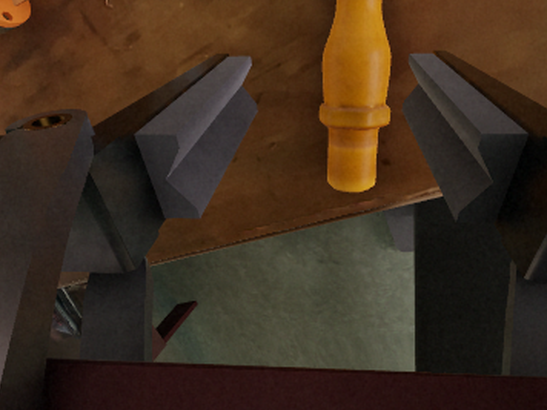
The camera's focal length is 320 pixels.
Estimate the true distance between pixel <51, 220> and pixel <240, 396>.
2.3 centimeters
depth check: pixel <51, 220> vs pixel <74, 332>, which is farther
pixel <74, 332>
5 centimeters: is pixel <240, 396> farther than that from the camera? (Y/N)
N
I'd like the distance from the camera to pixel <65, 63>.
21.3 centimeters
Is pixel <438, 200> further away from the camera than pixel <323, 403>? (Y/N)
Y
